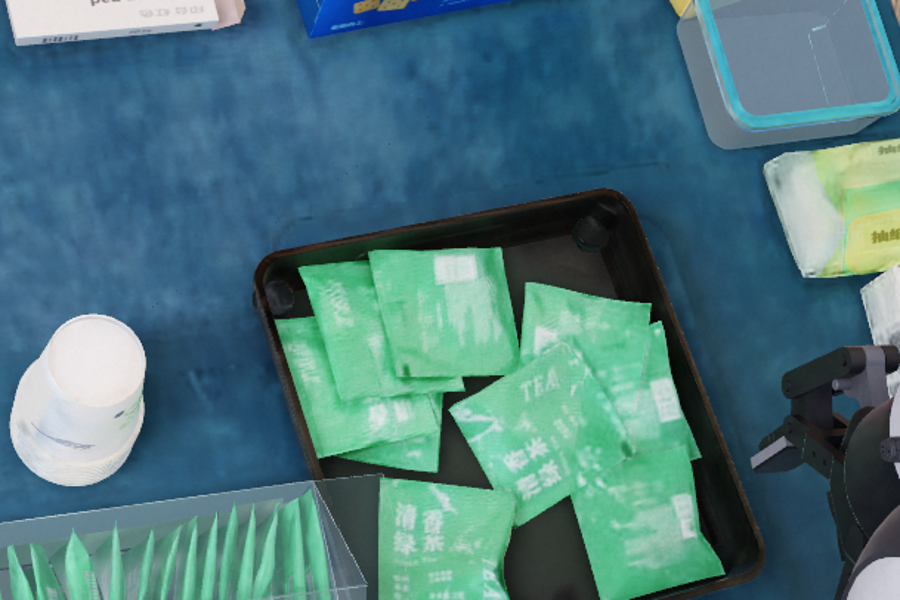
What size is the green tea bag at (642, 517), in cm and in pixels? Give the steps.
Real size ≈ 8.6 cm
Endpoints: (626, 460), (663, 589)
Apparent size = √((663 − 626)² + (589 − 460)²) = 134 px
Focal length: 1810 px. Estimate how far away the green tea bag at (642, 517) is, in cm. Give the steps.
Depth = focal length × real size ÷ apparent size = 1810 × 8.6 ÷ 134 = 116.2 cm
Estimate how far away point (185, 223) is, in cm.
113.4
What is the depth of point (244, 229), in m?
1.146
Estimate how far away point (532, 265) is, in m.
1.201
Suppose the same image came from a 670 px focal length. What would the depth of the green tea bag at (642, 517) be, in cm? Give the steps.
Depth = focal length × real size ÷ apparent size = 670 × 8.6 ÷ 134 = 43.0 cm
